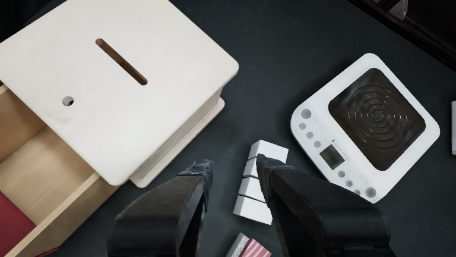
Does reaching the sushi block at (241, 238) mean moving the hand left or right?
Right
lateral offset of the white kitchen appliance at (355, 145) from the gripper fingers?
Right by 16.5cm
Give me the side offset to the white sushi roll block at (249, 209), measured from the fingertips.
Right by 2.2cm
what in-plane offset gets the end effector aligned with the spot at (129, 64) in the wrist cam view
Left by 8.5cm and up by 4.1cm
Relative to the gripper, how far over to the left or right is the spot at (332, 11)?
Right by 18.3cm
